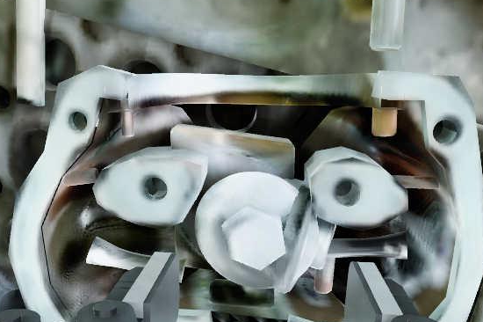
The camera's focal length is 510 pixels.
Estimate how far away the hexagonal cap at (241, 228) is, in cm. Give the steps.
Real size ~ 3.8 cm
Opposite edges: (230, 280), (254, 171)
Size in pixels = sqrt((254 - 230)**2 + (280 - 171)**2) = 112 px
Distance = focal length * real size / size in pixels = 510 * 3.8 / 112 = 17.3 cm
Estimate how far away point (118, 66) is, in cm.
19.1
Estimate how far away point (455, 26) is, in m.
0.203
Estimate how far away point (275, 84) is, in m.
0.182
